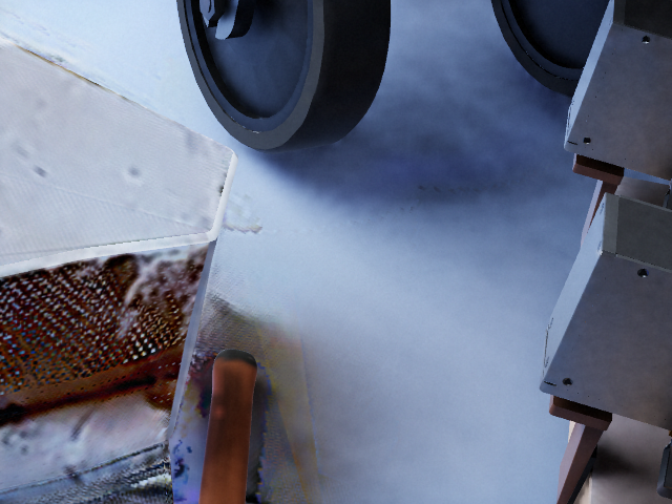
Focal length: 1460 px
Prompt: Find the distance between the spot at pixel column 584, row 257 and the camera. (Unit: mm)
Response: roughly 625 mm

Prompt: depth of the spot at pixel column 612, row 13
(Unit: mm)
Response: roughly 755 mm

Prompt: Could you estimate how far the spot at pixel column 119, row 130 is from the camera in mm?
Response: roughly 674 mm

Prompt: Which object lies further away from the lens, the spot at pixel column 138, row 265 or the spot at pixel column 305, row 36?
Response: the spot at pixel column 305, row 36

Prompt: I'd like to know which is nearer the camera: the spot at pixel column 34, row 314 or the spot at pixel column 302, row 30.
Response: the spot at pixel column 34, row 314

